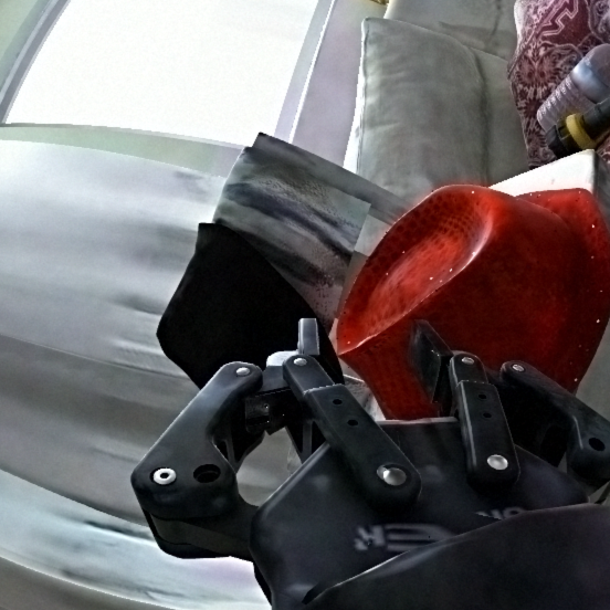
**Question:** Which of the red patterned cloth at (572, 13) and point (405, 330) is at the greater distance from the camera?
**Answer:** the red patterned cloth at (572, 13)

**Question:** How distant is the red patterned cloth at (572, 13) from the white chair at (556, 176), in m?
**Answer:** 0.361 m

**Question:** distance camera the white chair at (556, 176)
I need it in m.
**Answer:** 0.239 m

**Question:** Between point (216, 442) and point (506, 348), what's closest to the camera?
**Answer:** point (216, 442)

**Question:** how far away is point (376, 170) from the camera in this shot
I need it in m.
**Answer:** 0.592 m

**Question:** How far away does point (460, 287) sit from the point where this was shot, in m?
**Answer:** 0.187 m

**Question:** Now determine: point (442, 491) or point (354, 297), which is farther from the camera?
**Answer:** point (354, 297)

